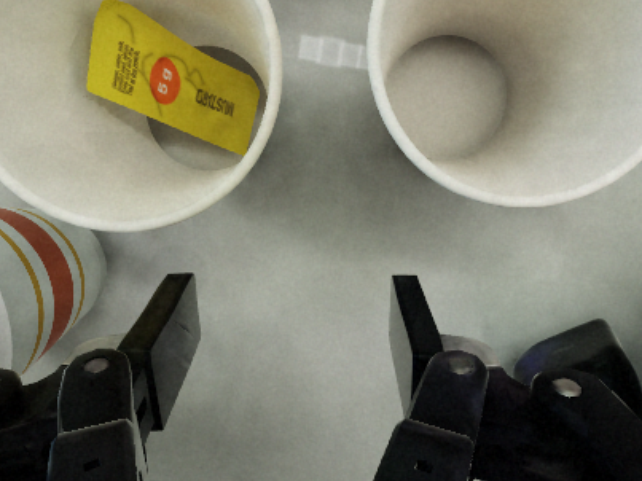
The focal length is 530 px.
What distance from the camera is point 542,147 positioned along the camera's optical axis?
0.635 ft

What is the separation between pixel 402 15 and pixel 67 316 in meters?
0.175

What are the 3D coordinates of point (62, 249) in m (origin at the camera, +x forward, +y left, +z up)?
(0.220, 0.107, -0.003)

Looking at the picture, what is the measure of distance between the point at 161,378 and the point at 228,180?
55 mm

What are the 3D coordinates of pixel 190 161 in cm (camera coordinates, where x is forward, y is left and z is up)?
(25.1, 6.2, 3.8)

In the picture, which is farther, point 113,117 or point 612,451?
point 113,117

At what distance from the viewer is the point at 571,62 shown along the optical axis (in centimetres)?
19.2

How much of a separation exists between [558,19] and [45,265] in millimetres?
210

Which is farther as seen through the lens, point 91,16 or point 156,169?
point 156,169

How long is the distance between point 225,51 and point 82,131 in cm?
8.2

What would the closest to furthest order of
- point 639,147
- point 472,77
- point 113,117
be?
point 639,147
point 113,117
point 472,77

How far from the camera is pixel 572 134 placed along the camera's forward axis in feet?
0.591

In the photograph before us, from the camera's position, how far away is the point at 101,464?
7.4 cm

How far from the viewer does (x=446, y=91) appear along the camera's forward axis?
0.246 metres

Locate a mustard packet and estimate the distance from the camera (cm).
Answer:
(144, 77), 20.3 cm

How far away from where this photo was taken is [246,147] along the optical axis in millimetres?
246

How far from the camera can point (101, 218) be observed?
0.483ft

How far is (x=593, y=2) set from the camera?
16.9cm

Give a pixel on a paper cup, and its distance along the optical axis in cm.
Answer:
[485, 93], 24.5 cm
